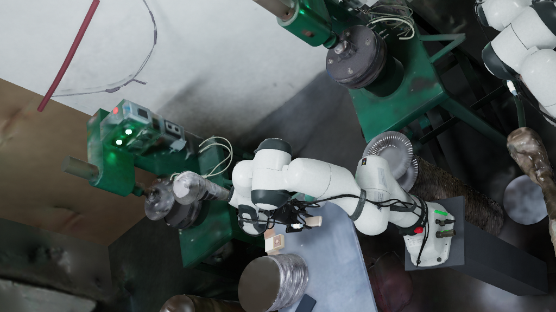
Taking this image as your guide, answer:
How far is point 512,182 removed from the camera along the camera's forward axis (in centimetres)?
289.4

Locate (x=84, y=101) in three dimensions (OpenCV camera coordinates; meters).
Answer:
(-1.166, -0.330, 3.877)

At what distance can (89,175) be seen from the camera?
2824mm

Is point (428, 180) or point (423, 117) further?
point (423, 117)

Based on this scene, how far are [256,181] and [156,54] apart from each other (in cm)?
201.4

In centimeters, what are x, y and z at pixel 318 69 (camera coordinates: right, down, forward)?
(25.8, -54.5, 404.0)

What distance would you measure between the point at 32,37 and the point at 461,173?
2.339 metres

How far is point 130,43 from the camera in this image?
3.587 m

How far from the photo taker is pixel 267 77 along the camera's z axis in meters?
4.007

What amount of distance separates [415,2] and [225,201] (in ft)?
5.363

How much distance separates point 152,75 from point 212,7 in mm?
593

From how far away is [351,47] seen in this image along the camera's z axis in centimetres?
241.3

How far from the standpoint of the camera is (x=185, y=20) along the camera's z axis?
3.531 m

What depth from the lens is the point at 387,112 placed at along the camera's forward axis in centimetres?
256.5

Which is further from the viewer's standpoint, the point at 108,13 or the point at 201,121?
the point at 201,121

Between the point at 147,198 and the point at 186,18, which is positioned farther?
the point at 186,18

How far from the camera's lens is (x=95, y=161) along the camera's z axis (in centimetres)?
292.4
